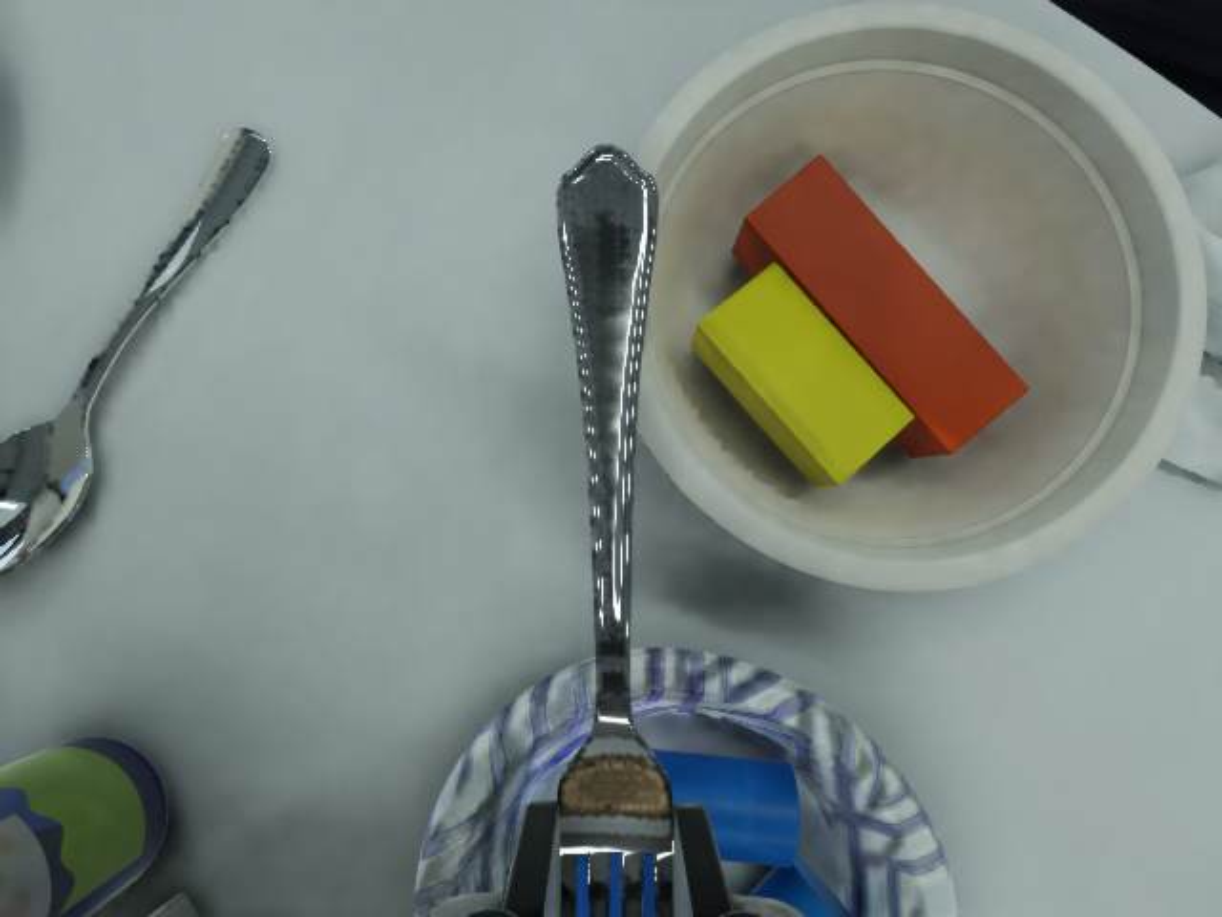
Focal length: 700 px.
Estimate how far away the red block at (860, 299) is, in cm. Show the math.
Actual span ≈ 8.9 cm
Opposite edges: (768, 196), (977, 431)
Span in the image = √((977 - 768)² + (431 - 196)²) = 314 px
Depth = focal length · actual span / span in the image = 700 · 8.9 / 314 = 19.8 cm
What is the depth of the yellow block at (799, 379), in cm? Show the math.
Actual span ≈ 6.0 cm
Opposite edges: (727, 299), (870, 458)
Span in the image = √((870 - 727)² + (458 - 299)²) = 214 px
Depth = focal length · actual span / span in the image = 700 · 6.0 / 214 = 19.6 cm
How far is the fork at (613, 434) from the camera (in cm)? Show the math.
Actual span ≈ 14.6 cm
Opposite edges: (613, 145), (615, 852)
Span in the image = √((615 - 613)² + (852 - 145)²) = 707 px
Depth = focal length · actual span / span in the image = 700 · 14.6 / 707 = 14.5 cm
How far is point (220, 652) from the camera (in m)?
0.231
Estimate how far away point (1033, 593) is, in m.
0.232
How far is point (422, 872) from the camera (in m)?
0.191
